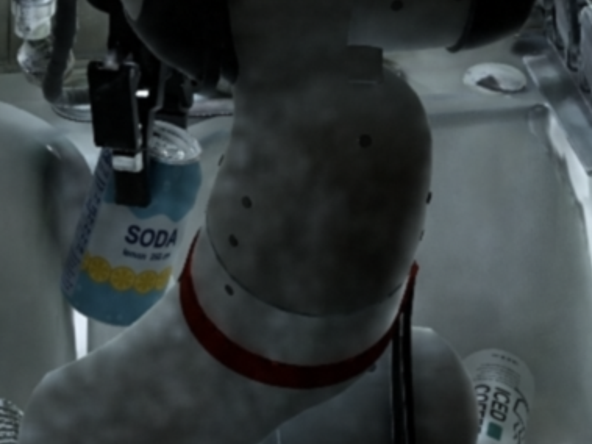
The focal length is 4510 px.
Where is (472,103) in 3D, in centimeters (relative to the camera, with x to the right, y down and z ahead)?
(12.4, -8.3, 317.7)

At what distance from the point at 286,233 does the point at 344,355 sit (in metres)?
0.105

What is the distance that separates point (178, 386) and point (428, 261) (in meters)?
0.864

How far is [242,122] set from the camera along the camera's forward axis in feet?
7.372

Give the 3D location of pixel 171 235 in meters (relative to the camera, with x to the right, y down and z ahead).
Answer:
(-0.077, 0.008, 2.798)

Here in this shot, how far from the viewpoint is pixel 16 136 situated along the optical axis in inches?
122.77

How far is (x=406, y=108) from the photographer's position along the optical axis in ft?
7.332

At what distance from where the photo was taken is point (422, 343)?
8.087 ft

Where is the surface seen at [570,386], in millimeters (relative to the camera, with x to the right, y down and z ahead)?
(195, 117, 3206)

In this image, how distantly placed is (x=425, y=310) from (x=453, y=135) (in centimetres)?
13.4

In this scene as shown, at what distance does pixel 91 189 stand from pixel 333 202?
0.602 meters

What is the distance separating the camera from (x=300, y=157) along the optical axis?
7.262 ft

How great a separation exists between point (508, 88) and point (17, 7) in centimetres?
43.4

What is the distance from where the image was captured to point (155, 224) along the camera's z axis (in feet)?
9.144

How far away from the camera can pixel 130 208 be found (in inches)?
109.50

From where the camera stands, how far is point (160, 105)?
2.756 metres

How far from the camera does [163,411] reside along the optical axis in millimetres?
2370
